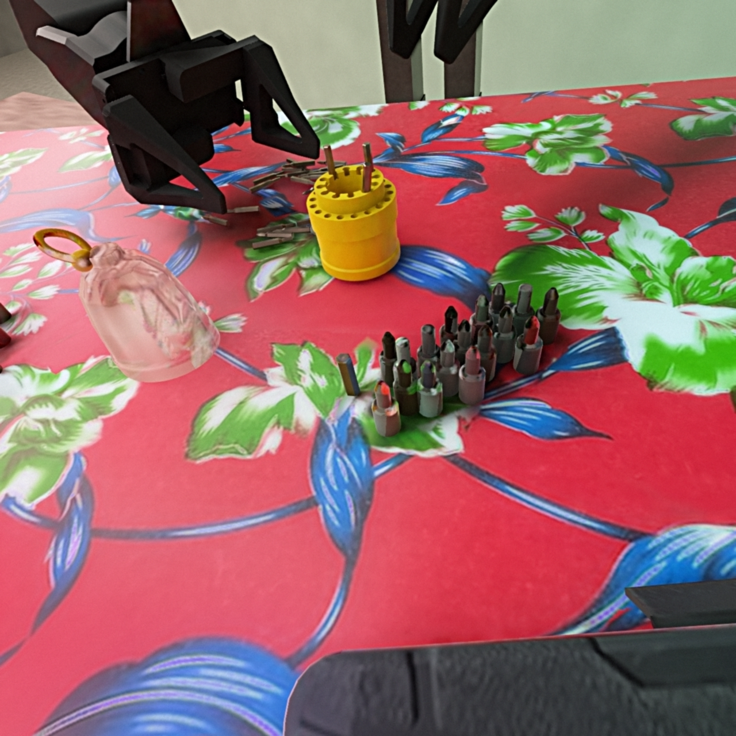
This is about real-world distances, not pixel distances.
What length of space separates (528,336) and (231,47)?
0.923 ft

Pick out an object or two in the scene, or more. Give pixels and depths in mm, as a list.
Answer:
- yellow tiered screwdriver bit holder [350,236]: 255 mm
- translucent dome [135,330]: 225 mm

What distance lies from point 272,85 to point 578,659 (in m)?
0.348

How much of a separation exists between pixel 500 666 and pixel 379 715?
0.029 meters

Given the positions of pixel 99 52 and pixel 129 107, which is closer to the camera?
pixel 129 107

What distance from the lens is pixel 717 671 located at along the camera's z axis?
10.1 cm

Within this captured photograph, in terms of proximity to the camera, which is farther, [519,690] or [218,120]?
[218,120]

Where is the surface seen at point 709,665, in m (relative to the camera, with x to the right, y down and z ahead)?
(0.073, 0.064, 0.102)

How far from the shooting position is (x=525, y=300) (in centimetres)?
21.5

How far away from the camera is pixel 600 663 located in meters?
0.104

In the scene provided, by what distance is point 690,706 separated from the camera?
98 mm

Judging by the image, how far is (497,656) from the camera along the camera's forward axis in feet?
0.356

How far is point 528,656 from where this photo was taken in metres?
0.107

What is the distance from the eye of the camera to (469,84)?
70.3 centimetres

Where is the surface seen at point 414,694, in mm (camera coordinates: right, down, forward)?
(10, 73, 105)

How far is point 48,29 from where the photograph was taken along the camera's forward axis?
0.317 meters

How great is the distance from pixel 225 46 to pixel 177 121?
60 millimetres
